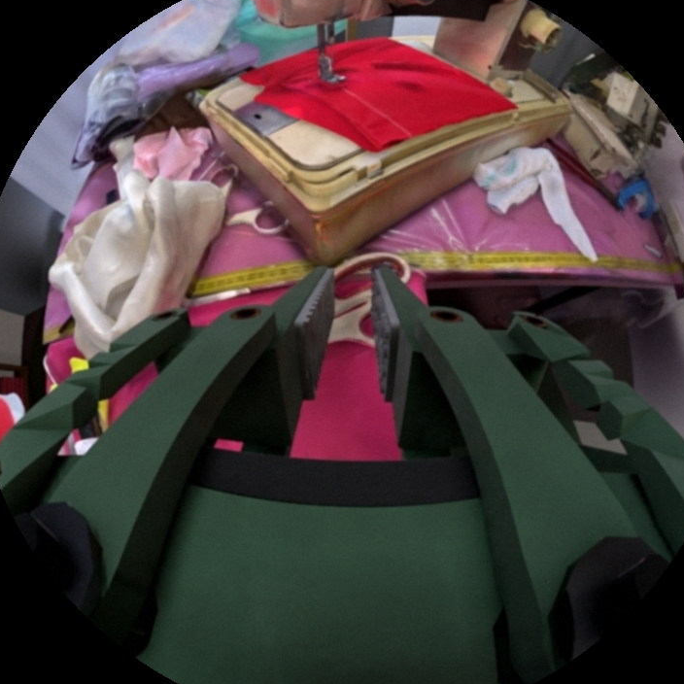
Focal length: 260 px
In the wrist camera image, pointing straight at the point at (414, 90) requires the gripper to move up.
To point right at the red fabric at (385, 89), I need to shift 0.02 meters to the right and 0.16 meters up.
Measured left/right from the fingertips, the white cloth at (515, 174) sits 0.17 meters to the right.
